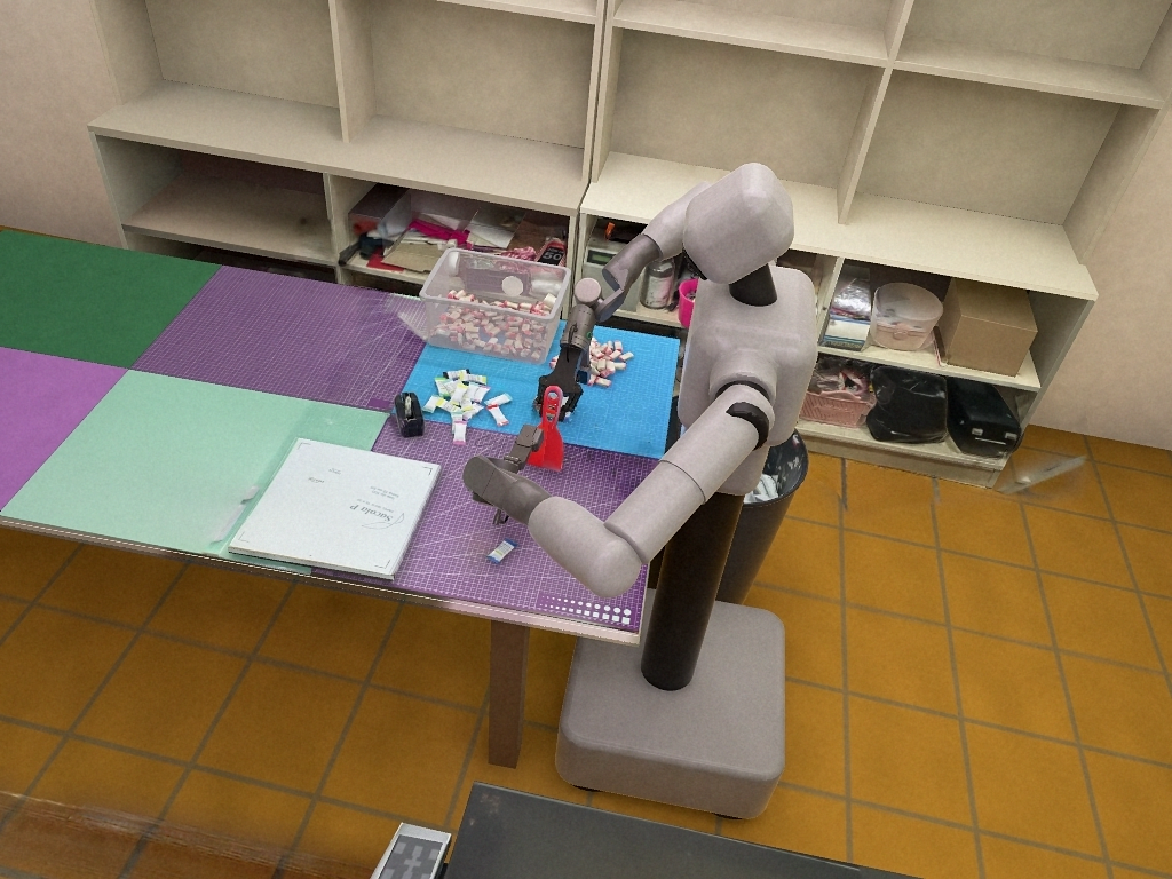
What's the actual width across the clear plastic bin at pixel (x=517, y=340)?

Approx. 1.1 ft.

So which is further, the purple cutting mat at pixel (x=238, y=319) or the light green mat at pixel (x=132, y=454)?

The purple cutting mat.

Which is further into the scene, the red plastic scraper or the green cutting mat at pixel (x=88, y=291)?

The green cutting mat.

Depth of the clear plastic bin at pixel (x=517, y=340) from the viewer?

Approx. 6.7 ft.

